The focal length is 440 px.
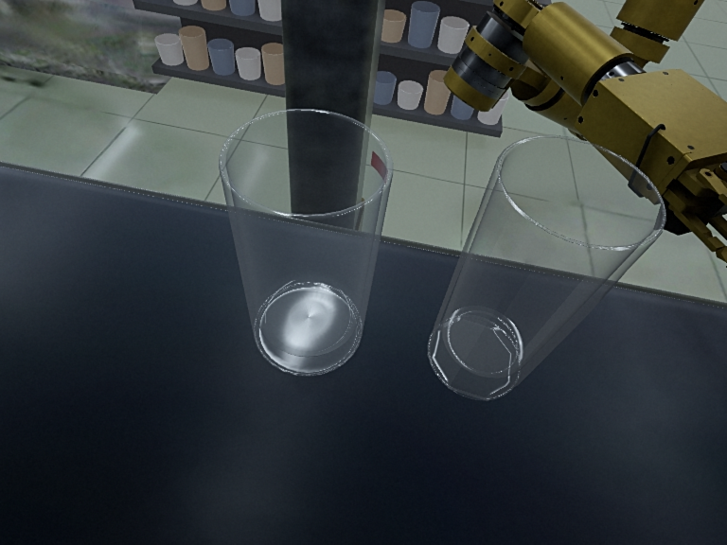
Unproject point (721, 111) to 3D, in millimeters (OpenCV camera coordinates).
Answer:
(255, -115, 316)

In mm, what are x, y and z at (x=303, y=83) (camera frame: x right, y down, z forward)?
(-98, -309, 727)

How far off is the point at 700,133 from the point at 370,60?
1.656 ft

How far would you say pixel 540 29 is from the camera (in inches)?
15.38

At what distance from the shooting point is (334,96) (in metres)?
0.735

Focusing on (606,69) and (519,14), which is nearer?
(606,69)

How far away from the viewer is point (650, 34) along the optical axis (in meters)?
0.554

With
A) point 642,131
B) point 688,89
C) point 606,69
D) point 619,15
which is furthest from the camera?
point 619,15

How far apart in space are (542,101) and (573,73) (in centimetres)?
13.3

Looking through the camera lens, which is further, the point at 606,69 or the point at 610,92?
the point at 606,69

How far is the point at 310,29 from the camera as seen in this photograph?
65.8 centimetres

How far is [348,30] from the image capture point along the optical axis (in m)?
0.650

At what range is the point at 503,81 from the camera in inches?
17.96

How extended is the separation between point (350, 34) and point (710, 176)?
53.1 cm

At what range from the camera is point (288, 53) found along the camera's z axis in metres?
0.693

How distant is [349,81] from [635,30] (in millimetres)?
396

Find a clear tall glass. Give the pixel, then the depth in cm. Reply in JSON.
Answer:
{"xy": [538, 226], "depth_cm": 15.6}

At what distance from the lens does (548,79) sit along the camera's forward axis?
47.3cm
